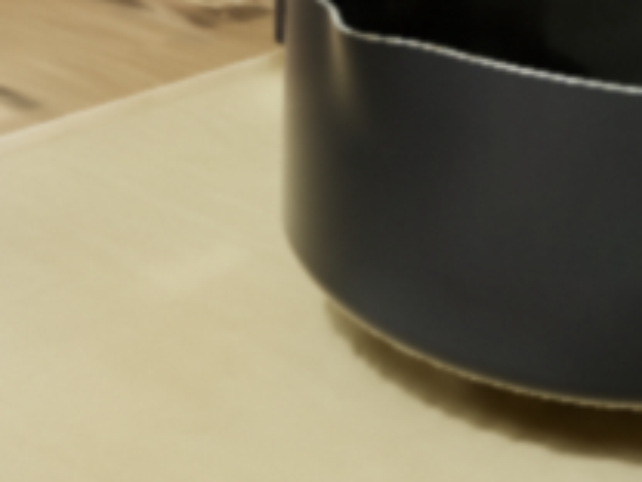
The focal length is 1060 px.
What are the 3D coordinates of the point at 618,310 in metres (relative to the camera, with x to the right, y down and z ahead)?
(0.072, 0.017, 0.253)

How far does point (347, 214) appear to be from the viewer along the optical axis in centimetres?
28.6

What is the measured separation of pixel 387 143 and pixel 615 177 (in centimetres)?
5.9

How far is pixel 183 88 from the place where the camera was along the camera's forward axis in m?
0.54

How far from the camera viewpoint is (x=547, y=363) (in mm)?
265

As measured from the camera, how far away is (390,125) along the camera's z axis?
262 millimetres

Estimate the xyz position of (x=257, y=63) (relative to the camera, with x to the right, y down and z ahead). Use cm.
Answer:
(-3.3, -9.5, 57.6)

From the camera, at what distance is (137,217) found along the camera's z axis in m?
0.42

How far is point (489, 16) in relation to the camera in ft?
1.37

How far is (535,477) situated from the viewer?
0.29 meters

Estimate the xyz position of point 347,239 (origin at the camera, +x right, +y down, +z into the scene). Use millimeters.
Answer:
(7, -1, 289)

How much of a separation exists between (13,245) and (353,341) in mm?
131

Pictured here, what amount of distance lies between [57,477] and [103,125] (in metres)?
0.23

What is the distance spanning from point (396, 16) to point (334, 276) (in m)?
0.14

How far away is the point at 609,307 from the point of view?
0.831 ft

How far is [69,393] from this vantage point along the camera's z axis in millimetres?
320
